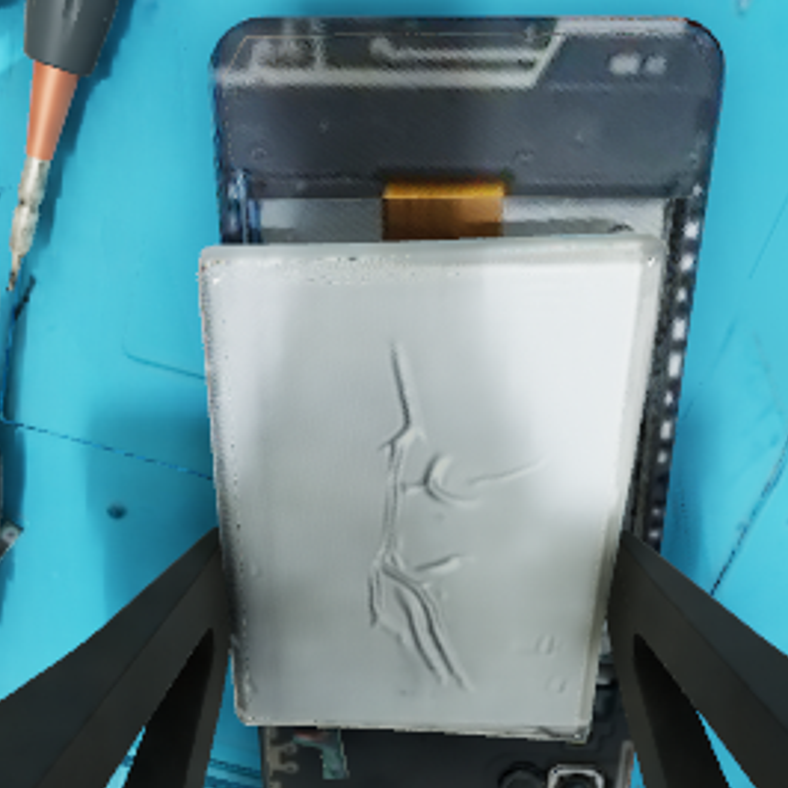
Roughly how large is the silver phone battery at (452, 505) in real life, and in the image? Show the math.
Real size ≈ 5.9 cm
Edge pixels: (219, 514), (624, 500)
Size in pixels = √((624 − 219)² + (514 − 500)²) = 405 px
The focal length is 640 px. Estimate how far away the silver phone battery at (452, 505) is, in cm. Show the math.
Depth = focal length × real size ÷ size in pixels = 640 × 5.9 ÷ 405 = 9.3 cm
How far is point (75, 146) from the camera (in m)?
0.104
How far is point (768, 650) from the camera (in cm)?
6.9
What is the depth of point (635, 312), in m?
0.084
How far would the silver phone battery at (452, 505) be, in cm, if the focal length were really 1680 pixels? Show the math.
Depth = focal length × real size ÷ size in pixels = 1680 × 5.9 ÷ 405 = 24.5 cm
